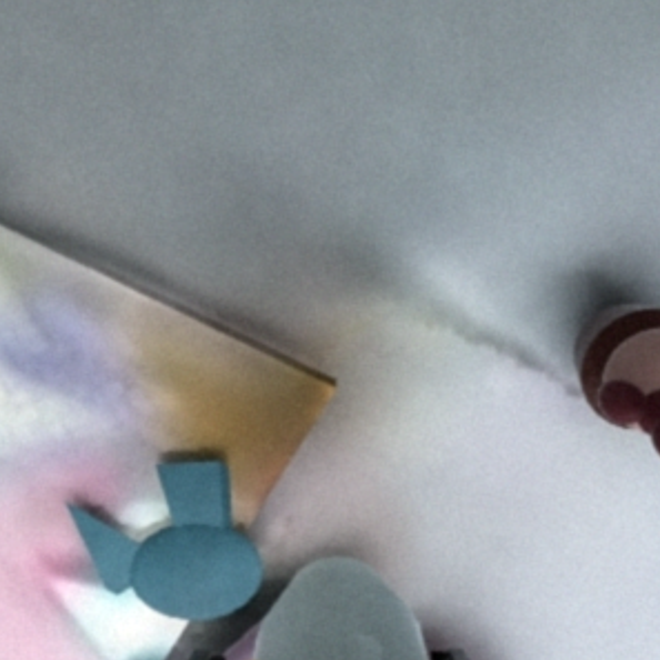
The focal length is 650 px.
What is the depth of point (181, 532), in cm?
17.5
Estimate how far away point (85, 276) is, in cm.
16.1
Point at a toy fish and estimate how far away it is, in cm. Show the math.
Pixel: (210, 552)
Edge pixels: (100, 577), (232, 522)
Span in the image = √((232 − 100)² + (577 − 522)²) = 143 px
Real span ≈ 4.1 cm
Depth = focal length × real span / span in the image = 650 × 4.1 / 143 = 18.6 cm
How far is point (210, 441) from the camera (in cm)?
17.3
